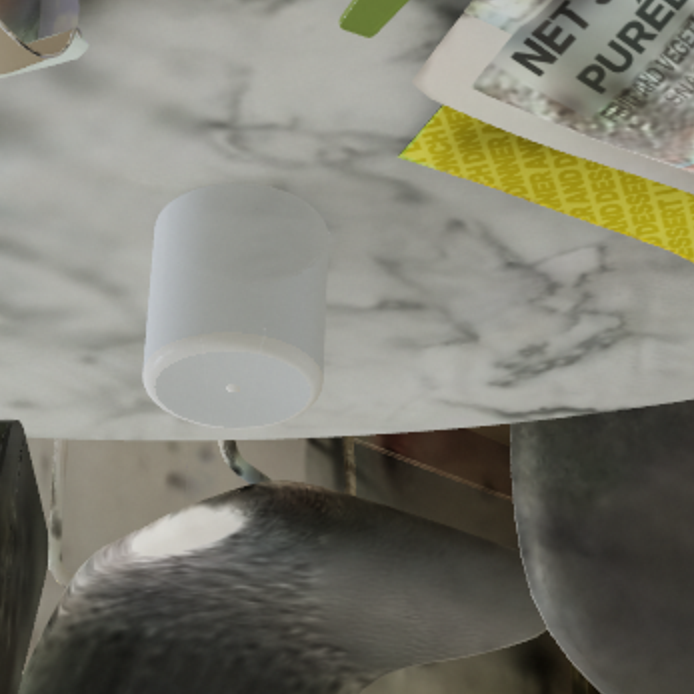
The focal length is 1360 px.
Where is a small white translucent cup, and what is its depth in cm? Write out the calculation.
Position in the image: (209, 303)
Endpoints: (230, 429), (241, 182)
Size in the image = √((241 - 230)² + (429 - 182)²) = 247 px
Real size ≈ 6.4 cm
Depth = focal length × real size / size in the image = 1360 × 6.4 / 247 = 35.2 cm
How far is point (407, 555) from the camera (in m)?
1.277
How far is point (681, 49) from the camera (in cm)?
28.2
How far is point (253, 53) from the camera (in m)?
0.311
